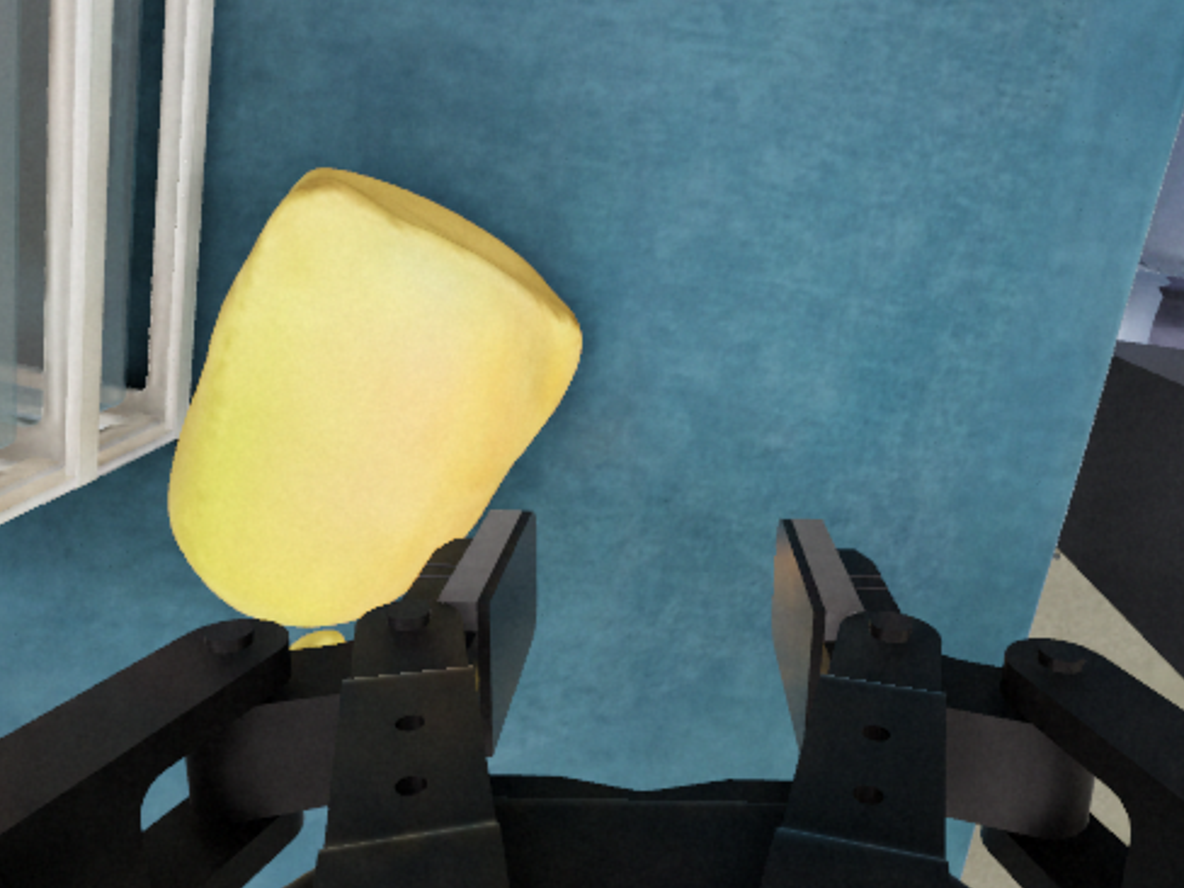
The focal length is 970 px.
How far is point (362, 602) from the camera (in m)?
0.334
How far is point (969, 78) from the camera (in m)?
0.365
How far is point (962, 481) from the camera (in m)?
0.408
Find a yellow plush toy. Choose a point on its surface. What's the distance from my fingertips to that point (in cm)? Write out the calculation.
Where the fingertips would meet: pixel (655, 583), depth ≈ 15.4 cm
Yellow plush toy: pixel (379, 394), depth ≈ 30.6 cm
Ahead = object depth − fingertip depth = 30.6 − 15.4 = 15.2 cm
Right of the fingertips ≈ -9.4 cm
Down from the fingertips ≈ -3.7 cm
Total distance = √(ahead² + right² + down²) = √(15.2² + (-9.4)² + (-3.7)²) = 18.3 cm
